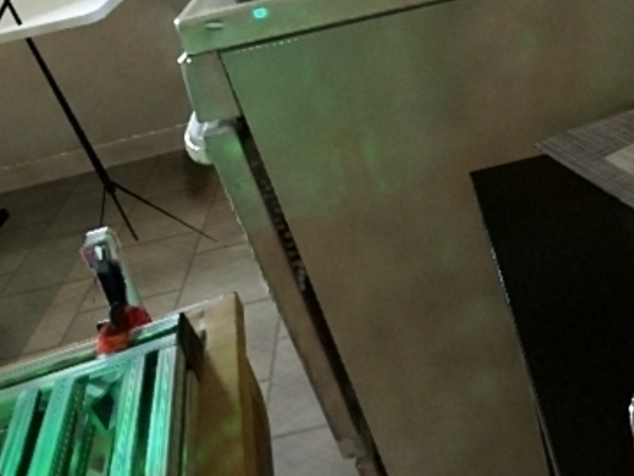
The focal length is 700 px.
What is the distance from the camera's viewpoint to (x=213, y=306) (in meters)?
0.658

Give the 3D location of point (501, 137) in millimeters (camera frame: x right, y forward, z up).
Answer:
(222, 793, 119)

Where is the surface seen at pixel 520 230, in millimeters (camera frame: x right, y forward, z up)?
(178, 576, 6)

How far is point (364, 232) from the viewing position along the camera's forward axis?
0.881 metres

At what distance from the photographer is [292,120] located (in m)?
0.804

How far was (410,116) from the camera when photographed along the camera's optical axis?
31.05 inches

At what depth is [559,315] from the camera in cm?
48.1

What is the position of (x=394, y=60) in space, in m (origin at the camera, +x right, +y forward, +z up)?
(0.090, 0.754, 0.195)

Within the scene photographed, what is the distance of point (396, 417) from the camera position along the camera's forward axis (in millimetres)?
1061

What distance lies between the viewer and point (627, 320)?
0.454 metres

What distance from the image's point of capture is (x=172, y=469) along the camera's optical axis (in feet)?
1.519

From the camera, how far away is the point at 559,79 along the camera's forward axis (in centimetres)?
74.6
